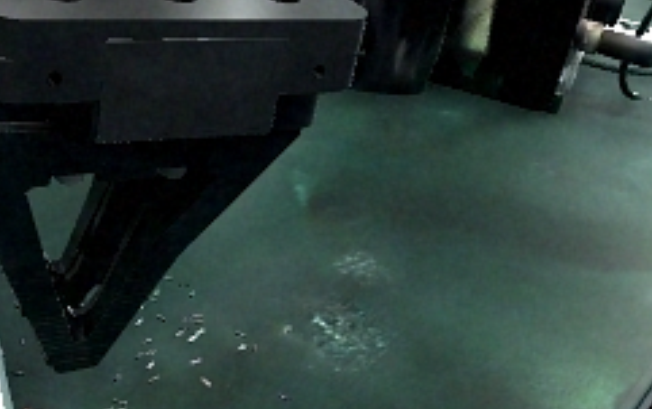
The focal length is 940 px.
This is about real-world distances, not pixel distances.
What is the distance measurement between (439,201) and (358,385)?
0.135m

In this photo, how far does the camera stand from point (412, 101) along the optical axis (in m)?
0.485

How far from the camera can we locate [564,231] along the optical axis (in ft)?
1.247

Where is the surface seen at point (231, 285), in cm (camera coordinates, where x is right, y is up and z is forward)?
(-3.0, -2.5, 29.5)

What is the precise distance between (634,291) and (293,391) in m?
0.150

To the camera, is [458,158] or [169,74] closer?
[169,74]

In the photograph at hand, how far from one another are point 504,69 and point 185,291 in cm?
26.8

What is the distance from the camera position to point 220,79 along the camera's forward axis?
148 mm

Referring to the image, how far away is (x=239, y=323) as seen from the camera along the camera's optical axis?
27.7cm

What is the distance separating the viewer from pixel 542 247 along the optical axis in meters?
0.363

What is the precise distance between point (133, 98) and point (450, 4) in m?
0.355

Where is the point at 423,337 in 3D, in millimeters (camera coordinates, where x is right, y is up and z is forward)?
(29, -40, 292)

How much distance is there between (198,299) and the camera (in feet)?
0.933

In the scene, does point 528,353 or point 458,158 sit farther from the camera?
point 458,158

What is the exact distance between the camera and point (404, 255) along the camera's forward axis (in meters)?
0.336

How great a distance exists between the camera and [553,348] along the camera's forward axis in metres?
0.301

